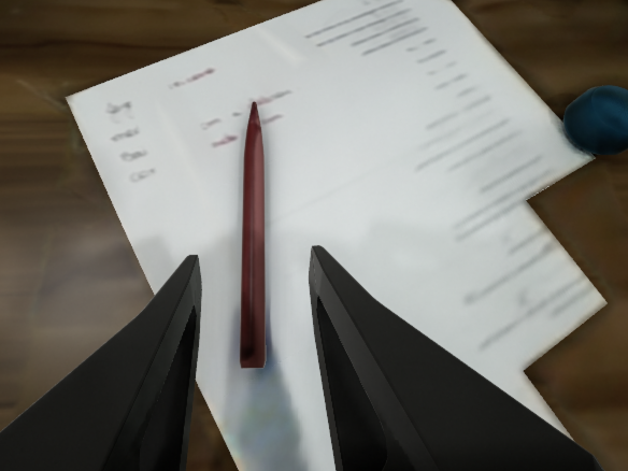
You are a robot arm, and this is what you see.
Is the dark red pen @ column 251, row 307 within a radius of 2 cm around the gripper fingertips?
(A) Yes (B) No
(B) No
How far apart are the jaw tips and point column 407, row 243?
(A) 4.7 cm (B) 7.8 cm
(B) 7.8 cm
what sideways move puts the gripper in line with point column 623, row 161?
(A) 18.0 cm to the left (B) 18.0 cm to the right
(B) 18.0 cm to the right
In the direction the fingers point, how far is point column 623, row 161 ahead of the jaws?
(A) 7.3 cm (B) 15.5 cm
(A) 7.3 cm
